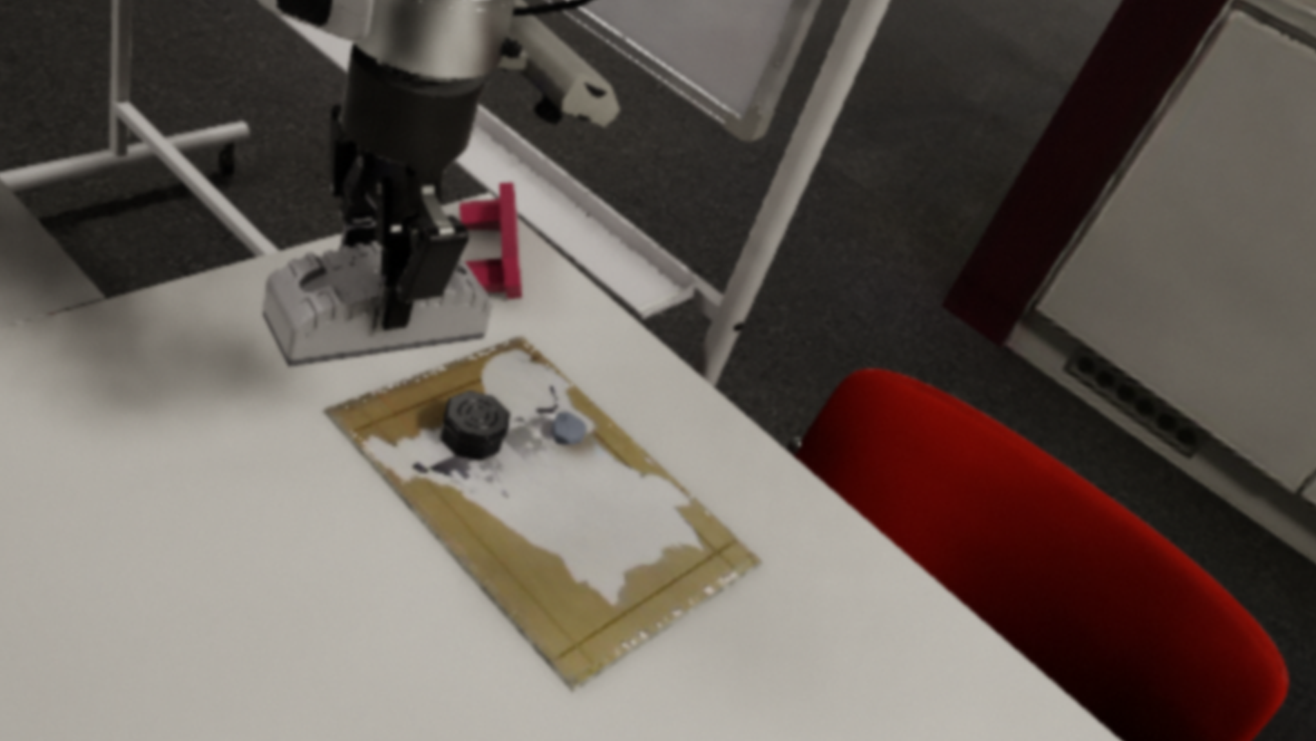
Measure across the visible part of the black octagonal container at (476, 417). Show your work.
Physical size ≈ 5.4 cm
Edge pixels: (468, 457), (482, 393)
Size in pixels = sqrt((482 - 468)^2 + (457 - 393)^2) = 66 px
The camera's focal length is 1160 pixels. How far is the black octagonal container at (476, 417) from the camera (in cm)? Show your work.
Distance = focal length * physical size / size in pixels = 1160 * 5.4 / 66 = 94.9 cm
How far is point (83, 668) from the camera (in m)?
0.696
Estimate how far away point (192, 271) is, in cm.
213.9
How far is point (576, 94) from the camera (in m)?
0.647
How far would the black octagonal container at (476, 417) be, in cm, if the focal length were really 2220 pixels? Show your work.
Distance = focal length * physical size / size in pixels = 2220 * 5.4 / 66 = 181.6 cm
